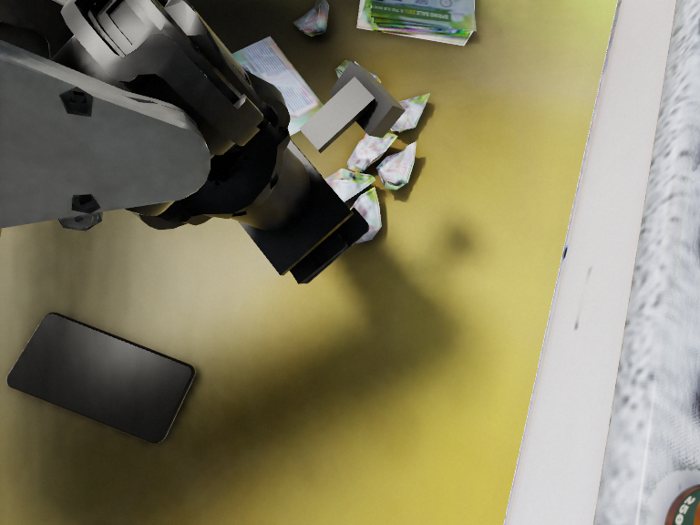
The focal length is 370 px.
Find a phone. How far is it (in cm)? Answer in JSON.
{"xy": [67, 360], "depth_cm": 36.1}
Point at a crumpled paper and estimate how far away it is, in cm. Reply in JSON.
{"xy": [307, 25], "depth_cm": 49.2}
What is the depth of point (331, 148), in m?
0.46
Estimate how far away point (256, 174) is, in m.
0.19
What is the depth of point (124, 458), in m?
0.35
